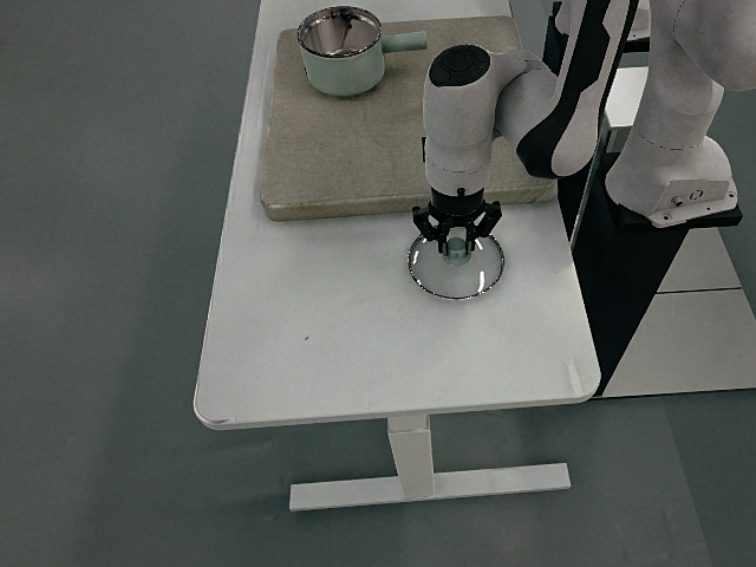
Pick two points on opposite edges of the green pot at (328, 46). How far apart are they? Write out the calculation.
Actual span ≈ 23.4 cm
Edges: (303, 60), (423, 31)
Span in pixels = sqrt((423 - 303)^2 + (60 - 31)^2) = 123 px
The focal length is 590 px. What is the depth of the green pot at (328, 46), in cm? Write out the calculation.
Depth = focal length * actual span / span in pixels = 590 * 23.4 / 123 = 112.2 cm
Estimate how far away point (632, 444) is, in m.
1.604
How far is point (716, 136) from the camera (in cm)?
227.2
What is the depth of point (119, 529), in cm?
149.8
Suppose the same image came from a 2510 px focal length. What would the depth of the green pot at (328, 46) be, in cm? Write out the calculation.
Depth = focal length * actual span / span in pixels = 2510 * 23.4 / 123 = 477.5 cm
